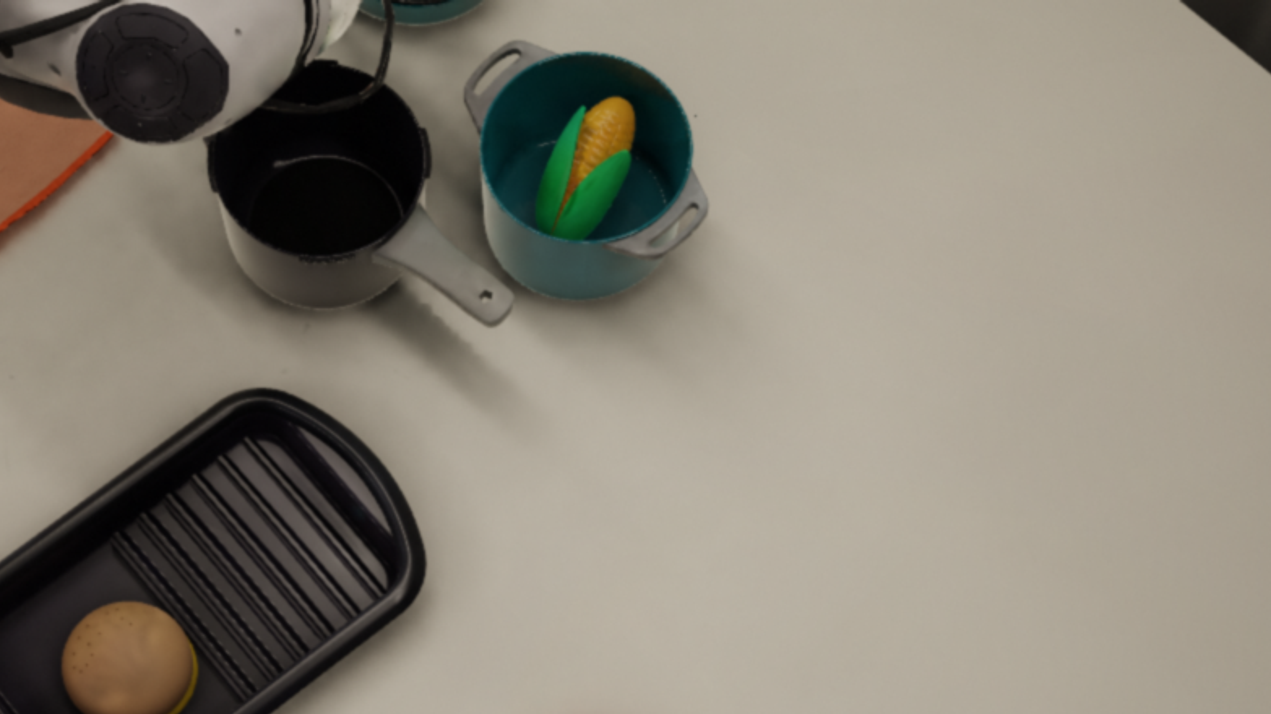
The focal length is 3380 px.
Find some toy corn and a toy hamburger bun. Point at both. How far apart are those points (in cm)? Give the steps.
Toy corn: pixel (570, 189), depth ≈ 181.8 cm
Toy hamburger bun: pixel (133, 674), depth ≈ 173.9 cm
Difference in the image plane ≈ 34.3 cm
Depth difference = 181.8 − 173.9 = 7.9 cm
Total distance = √(difference in the image plane² + depth difference²) = √(34.3² + 7.9²) = 35.2 cm
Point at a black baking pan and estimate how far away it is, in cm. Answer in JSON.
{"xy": [185, 533], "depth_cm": 179.6}
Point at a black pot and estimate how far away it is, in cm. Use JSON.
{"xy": [330, 221], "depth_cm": 186.0}
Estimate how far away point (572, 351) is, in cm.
183.6
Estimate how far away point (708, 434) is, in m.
1.819
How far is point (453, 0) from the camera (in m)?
1.880
